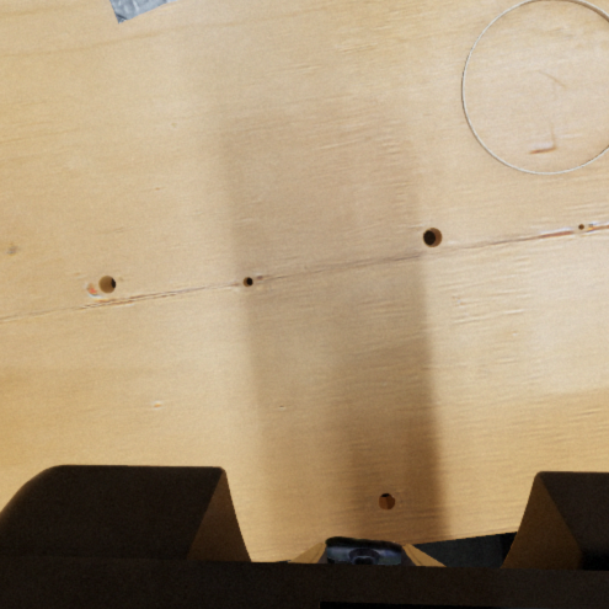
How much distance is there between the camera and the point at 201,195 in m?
0.241

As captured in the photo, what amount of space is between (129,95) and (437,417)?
0.214 meters

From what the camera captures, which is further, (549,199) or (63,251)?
(63,251)

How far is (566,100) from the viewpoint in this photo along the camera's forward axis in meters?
0.223

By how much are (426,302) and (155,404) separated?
0.468ft

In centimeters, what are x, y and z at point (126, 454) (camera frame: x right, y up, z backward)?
(-8.9, -7.5, -25.8)

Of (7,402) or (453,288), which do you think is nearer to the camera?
(453,288)

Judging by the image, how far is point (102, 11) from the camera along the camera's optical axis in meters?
0.235

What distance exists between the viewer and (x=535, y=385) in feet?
0.783

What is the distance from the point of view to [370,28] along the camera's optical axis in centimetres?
22.7

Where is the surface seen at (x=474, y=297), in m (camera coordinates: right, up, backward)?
(0.081, 0.004, -0.236)

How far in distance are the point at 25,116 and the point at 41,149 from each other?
1.7cm

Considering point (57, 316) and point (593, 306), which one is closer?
point (593, 306)

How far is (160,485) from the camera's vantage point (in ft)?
0.157

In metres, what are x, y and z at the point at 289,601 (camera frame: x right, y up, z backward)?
(-0.001, -0.021, -0.036)

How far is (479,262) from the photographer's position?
0.234 m

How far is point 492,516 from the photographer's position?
0.247 metres

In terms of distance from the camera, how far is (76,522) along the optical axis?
0.045 metres

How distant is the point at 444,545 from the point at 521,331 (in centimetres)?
107.8

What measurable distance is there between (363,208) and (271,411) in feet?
0.357

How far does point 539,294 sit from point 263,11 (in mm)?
185
